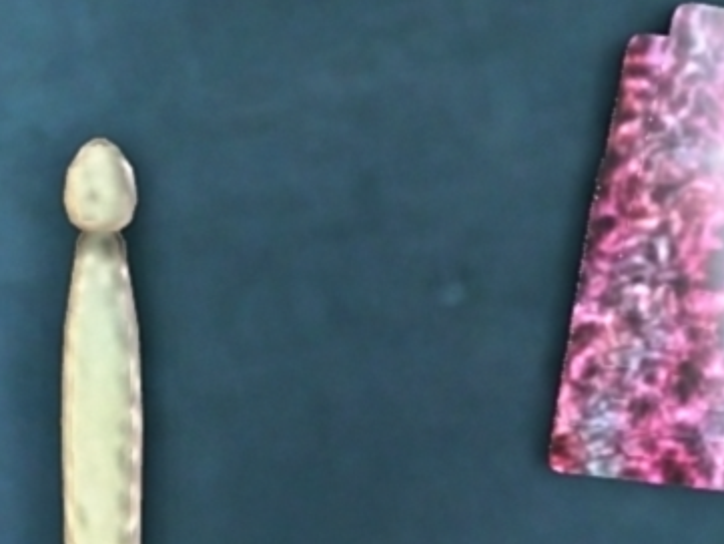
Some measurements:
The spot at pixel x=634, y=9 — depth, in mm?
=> 160 mm.
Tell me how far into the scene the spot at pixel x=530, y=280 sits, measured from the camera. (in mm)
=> It's 158 mm away.
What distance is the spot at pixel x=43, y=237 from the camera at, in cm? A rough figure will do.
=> It's about 12 cm away.
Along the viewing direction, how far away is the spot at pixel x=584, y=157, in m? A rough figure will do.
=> Looks like 0.16 m.
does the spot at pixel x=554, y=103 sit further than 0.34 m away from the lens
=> nope
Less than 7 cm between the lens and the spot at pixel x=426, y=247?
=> nope
